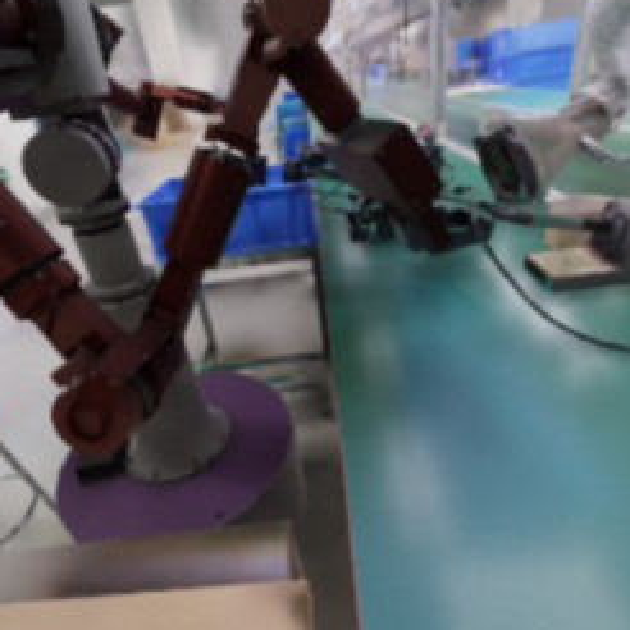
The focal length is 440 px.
What's the depth of point (267,539) in this frame? Give it in centimeters. Leave out the unit.
Answer:
46
What's the additional depth of point (311,167) compared with point (257,37)? Give it in centimeters. Leave out the unit.
Answer:
84
What's the front-to-back distance from point (265,495) to point (152,90), relative to the camera? Give it in centimeters. Leave out the unit.
Answer:
39
